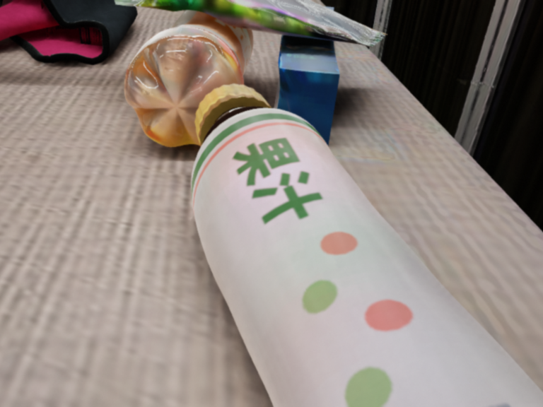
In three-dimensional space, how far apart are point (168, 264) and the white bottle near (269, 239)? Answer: About 7.4 cm apart.
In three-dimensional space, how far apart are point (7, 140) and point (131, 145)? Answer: About 7.1 cm apart.
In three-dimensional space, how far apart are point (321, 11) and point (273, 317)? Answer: About 26.1 cm apart.
